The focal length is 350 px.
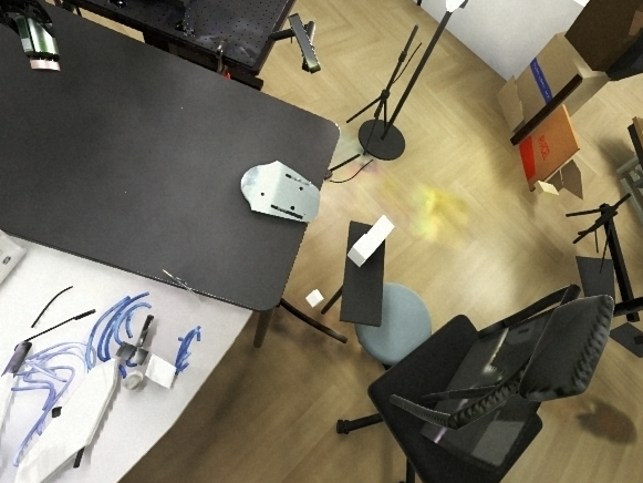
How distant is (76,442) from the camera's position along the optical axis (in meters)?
0.71

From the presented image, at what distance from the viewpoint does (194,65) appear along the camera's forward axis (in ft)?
3.85

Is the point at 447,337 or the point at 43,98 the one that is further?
the point at 447,337

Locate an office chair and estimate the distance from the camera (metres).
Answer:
(505, 367), 0.926 metres

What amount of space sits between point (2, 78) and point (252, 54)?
0.67 m

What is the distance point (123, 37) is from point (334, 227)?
3.729 ft

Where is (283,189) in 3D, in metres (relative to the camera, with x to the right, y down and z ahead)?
(-0.101, -0.149, 1.025)

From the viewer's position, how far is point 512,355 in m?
0.94

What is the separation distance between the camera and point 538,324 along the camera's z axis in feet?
3.06

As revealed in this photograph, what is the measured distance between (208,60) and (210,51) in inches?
41.07

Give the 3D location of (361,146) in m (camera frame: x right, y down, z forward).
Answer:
(0.260, -0.590, 2.155)

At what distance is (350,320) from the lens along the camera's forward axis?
3.194 ft

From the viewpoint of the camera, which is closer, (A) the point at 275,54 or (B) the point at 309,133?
(B) the point at 309,133

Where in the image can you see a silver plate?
(268,184)

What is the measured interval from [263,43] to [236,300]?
93.7cm

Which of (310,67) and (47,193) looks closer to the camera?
(47,193)

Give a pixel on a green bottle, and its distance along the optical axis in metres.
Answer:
(40, 38), 0.905 metres

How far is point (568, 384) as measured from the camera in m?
0.55

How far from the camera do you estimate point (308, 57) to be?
104.7 cm

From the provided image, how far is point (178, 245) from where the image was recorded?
920mm
